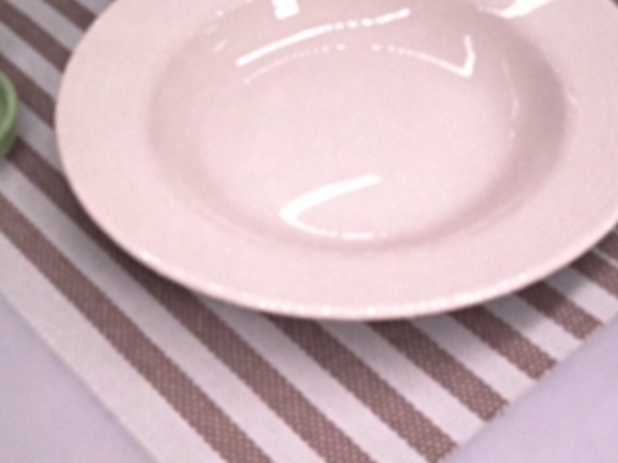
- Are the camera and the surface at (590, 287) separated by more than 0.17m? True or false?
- true
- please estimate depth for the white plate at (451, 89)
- about 0.412m
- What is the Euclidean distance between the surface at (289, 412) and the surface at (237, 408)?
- about 0.016m
